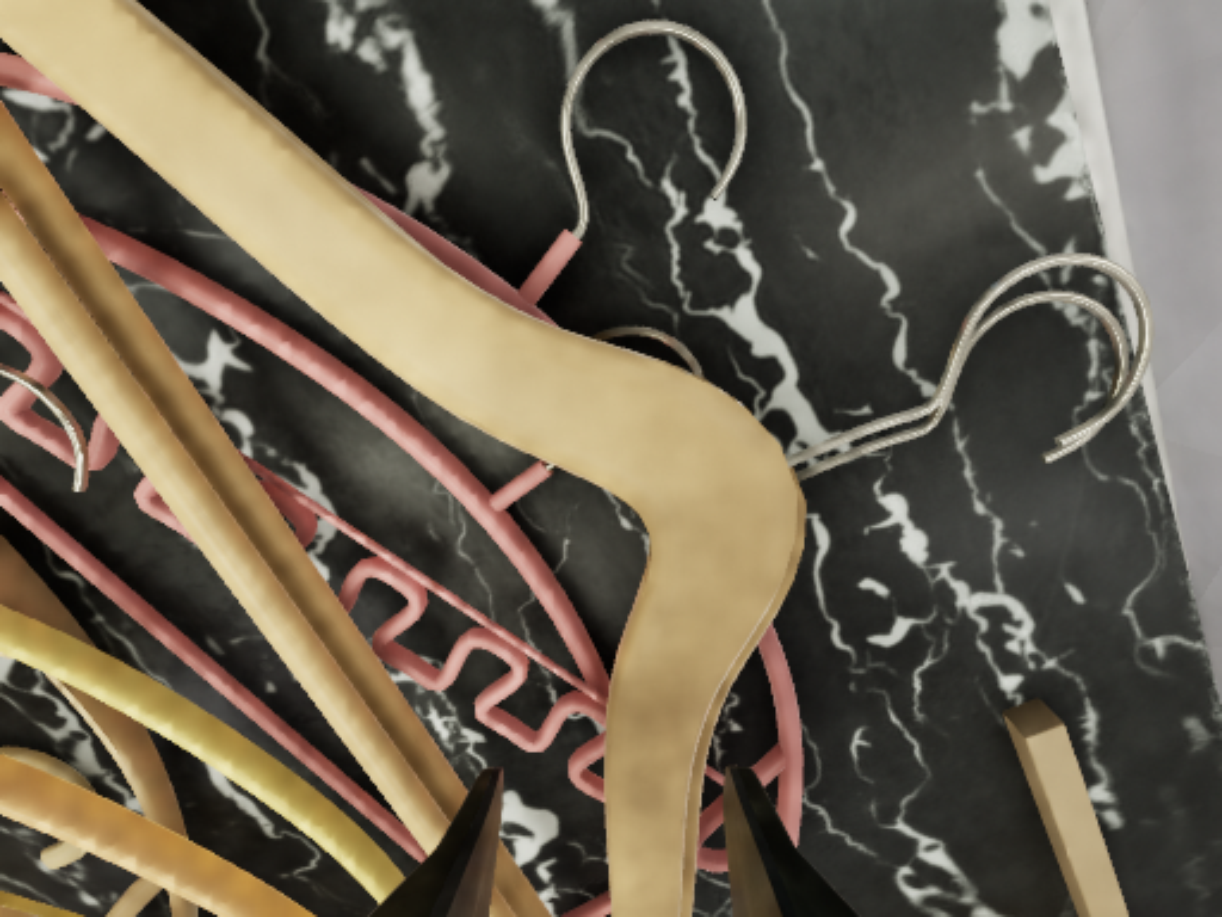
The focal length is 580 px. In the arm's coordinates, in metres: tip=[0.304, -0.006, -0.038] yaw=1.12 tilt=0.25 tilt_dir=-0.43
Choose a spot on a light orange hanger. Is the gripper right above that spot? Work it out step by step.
Light orange hanger: at (101, 829)
Spot straight below the gripper: (606, 728)
Error right in the image ≈ -0.142 m
Error up in the image ≈ -0.024 m
Image right, in the arm's axes = (cos(yaw), sin(yaw)) = (cos(1.12), sin(1.12)) = (0.436, 0.900)
Image up, in the arm's axes = (-sin(yaw), cos(yaw)) = (-0.900, 0.436)
Move = error right × image right + error up × image up = -0.142 × (0.436, 0.900) + (-0.024) × (-0.900, 0.436) = (-0.040, -0.138) m
New position = tip + move = (0.304, -0.006) + (-0.040, -0.138) = (0.264, -0.144) m
Length of the move = √((-0.040)² + (-0.138)²) = 0.144 m
Lined up (within 0.02 m)? 0.144 ≥ 0.02, so no
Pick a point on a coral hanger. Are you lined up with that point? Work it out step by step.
Coral hanger: at (461, 476)
Spot straight below the gripper: (606, 728)
Error right in the image ≈ -0.044 m
Error up in the image ≈ 0.065 m
Image right, in the arm's axes = (cos(yaw), sin(yaw)) = (cos(1.12), sin(1.12)) = (0.436, 0.900)
Image up, in the arm's axes = (-sin(yaw), cos(yaw)) = (-0.900, 0.436)
Move = error right × image right + error up × image up = -0.044 × (0.436, 0.900) + 0.065 × (-0.900, 0.436) = (-0.078, -0.011) m
New position = tip + move = (0.304, -0.006) + (-0.078, -0.011) = (0.226, -0.017) m
Length of the move = √((-0.078)² + (-0.011)²) = 0.079 m
Lined up (within 0.02 m)? 0.079 ≥ 0.02, so no
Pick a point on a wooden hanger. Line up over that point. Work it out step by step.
Wooden hanger: at (574, 421)
Spot straight below the gripper: (606, 728)
Error right in the image ≈ -0.008 m
Error up in the image ≈ 0.092 m
Image right, in the arm's axes = (cos(yaw), sin(yaw)) = (cos(1.12), sin(1.12)) = (0.436, 0.900)
Image up, in the arm's axes = (-sin(yaw), cos(yaw)) = (-0.900, 0.436)
Move = error right × image right + error up × image up = -0.008 × (0.436, 0.900) + 0.092 × (-0.900, 0.436) = (-0.086, 0.033) m
New position = tip + move = (0.304, -0.006) + (-0.086, 0.033) = (0.218, 0.027) m
Length of the move = √((-0.086)² + 0.033²) = 0.092 m
Lined up before the move (within 0.02 m)? 0.092 ≥ 0.02, so no
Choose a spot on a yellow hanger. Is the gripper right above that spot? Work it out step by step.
Yellow hanger: at (311, 805)
Spot straight below the gripper: (606, 728)
Error right in the image ≈ -0.097 m
Error up in the image ≈ -0.043 m
Image right, in the arm's axes = (cos(yaw), sin(yaw)) = (cos(1.12), sin(1.12)) = (0.436, 0.900)
Image up, in the arm's axes = (-sin(yaw), cos(yaw)) = (-0.900, 0.436)
Move = error right × image right + error up × image up = -0.097 × (0.436, 0.900) + (-0.043) × (-0.900, 0.436) = (-0.004, -0.106) m
New position = tip + move = (0.304, -0.006) + (-0.004, -0.106) = (0.300, -0.112) m
Length of the move = √((-0.004)² + (-0.106)²) = 0.106 m
Lined up (within 0.02 m)? 0.106 ≥ 0.02, so no
